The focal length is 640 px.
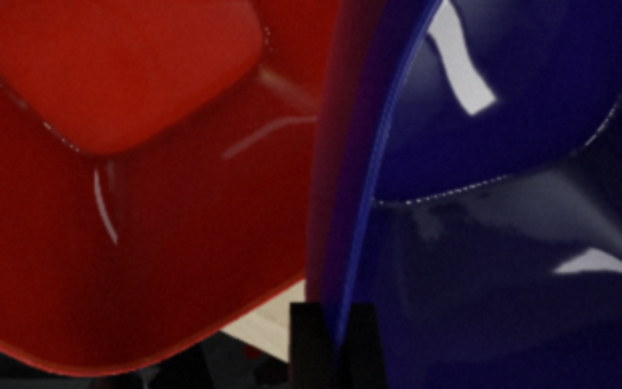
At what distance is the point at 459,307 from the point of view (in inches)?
8.61

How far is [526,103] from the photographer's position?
8.32 inches

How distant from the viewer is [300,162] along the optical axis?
288 mm

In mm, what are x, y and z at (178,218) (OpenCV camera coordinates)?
(-61, 10, 291)

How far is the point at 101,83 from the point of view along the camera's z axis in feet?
0.877

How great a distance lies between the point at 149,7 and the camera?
0.254m

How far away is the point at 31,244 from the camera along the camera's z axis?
0.849 feet

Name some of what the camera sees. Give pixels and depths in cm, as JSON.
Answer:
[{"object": "red bowl", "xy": [71, 77], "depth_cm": 26.0}]

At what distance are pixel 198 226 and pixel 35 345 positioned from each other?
0.271 feet

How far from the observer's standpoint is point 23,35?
242 millimetres

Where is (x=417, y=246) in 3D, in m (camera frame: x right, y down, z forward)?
(0.035, 0.016, 0.219)

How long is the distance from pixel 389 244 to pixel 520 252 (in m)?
0.050

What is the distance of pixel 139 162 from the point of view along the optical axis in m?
0.294
